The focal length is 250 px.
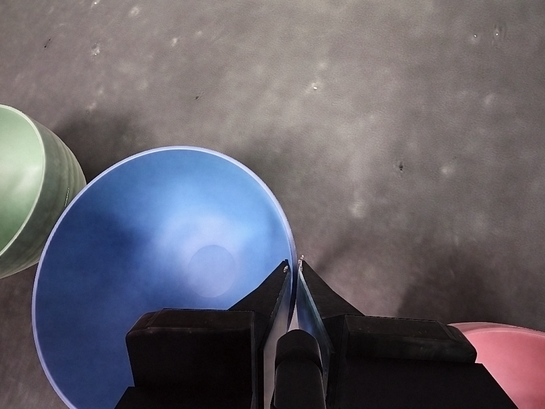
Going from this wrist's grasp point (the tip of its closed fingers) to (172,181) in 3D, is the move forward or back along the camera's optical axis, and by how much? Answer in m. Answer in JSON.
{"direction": "forward", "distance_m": 0.049}

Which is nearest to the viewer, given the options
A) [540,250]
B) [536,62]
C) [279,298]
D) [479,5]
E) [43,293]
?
[279,298]

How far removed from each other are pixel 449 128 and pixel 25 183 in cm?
42.7

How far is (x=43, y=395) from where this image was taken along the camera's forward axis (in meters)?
0.23

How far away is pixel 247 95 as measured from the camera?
264 mm

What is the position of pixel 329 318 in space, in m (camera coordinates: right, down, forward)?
(0.016, 0.031, 0.065)

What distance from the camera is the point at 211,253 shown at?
0.20 meters

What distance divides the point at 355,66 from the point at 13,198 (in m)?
0.38

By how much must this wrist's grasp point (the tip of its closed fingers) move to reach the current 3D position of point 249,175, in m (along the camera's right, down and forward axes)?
(-0.024, -0.051, 0.008)

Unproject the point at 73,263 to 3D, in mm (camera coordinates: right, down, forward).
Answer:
(-124, 37, 161)

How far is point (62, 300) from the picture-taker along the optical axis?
0.500ft

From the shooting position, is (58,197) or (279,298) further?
(58,197)

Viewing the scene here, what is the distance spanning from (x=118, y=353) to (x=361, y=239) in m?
0.19

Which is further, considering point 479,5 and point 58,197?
point 479,5

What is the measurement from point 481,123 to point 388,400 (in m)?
0.27

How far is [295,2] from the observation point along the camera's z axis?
0.28 m

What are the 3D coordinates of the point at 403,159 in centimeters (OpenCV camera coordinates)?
(12.2, -4.2, 22.1)

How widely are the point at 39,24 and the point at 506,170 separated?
0.57 meters

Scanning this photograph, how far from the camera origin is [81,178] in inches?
9.02

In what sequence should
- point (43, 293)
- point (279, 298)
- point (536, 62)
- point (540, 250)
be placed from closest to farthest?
point (279, 298) → point (43, 293) → point (540, 250) → point (536, 62)

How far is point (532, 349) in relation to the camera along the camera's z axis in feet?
0.46

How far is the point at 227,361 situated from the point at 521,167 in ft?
0.91

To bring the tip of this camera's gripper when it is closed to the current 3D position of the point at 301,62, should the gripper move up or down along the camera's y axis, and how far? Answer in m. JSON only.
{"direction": "up", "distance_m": 0.187}

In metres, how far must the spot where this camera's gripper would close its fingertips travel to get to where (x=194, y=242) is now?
0.10

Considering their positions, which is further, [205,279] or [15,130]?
[15,130]

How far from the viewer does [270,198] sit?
0.433ft

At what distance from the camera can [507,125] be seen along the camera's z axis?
212 mm
